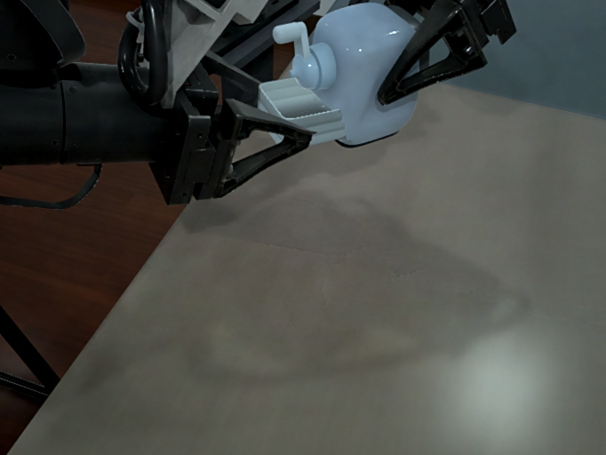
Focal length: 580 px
(1) Camera-to-light blue container located at x=338, y=53 range? Use m. Digits only.
Solution: 0.371
(2) Estimate how far from the lens the spot at pixel x=474, y=5 is. Use m. Digits only.
Solution: 0.350
(3) Depth reading at the spot at pixel x=317, y=63? Use m. Digits only.
Solution: 0.373
(4) If you measured straight from the spot at pixel x=474, y=5 to the light blue container located at x=338, y=53 with a ruler, what would you get? Use m. Digits only.
Solution: 0.090
(5) Are the camera and the spot at pixel x=37, y=52 less than 0.1 m apart? (Y/N)
Solution: N
(6) What distance separates the spot at pixel x=322, y=55 from the camera? Use m. Digits only.
Solution: 0.373
(7) Tell me the distance between the spot at pixel x=302, y=18 and the spot at pixel x=37, y=52. Use m. Digits only.
Solution: 0.533
